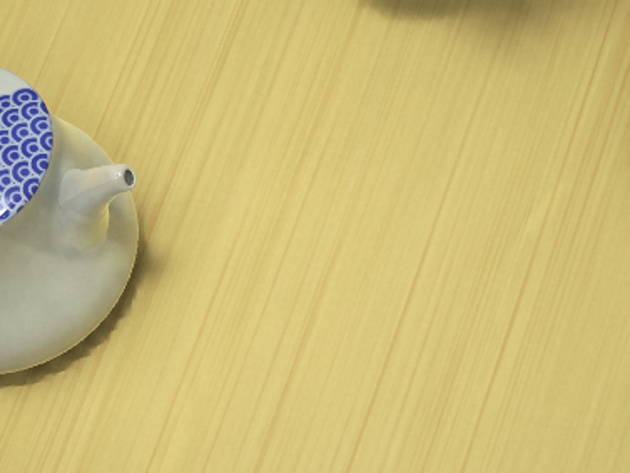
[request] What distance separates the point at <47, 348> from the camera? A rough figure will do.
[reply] 88 cm
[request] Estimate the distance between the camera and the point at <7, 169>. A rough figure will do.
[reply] 85 cm
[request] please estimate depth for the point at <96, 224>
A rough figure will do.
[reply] 87 cm
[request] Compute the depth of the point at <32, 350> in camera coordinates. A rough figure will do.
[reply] 88 cm
